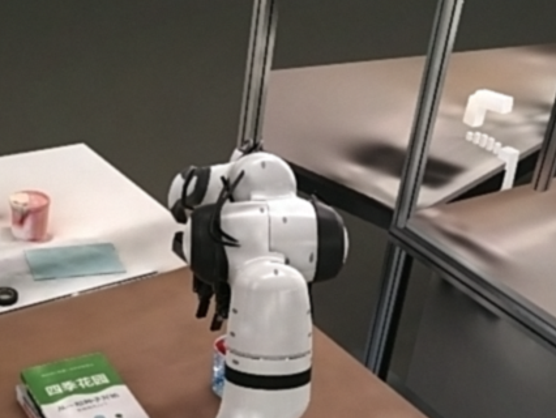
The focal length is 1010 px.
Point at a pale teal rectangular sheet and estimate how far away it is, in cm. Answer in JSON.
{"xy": [61, 268], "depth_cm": 241.1}
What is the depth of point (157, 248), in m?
2.54
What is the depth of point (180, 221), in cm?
171.8
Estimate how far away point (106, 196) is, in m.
2.76
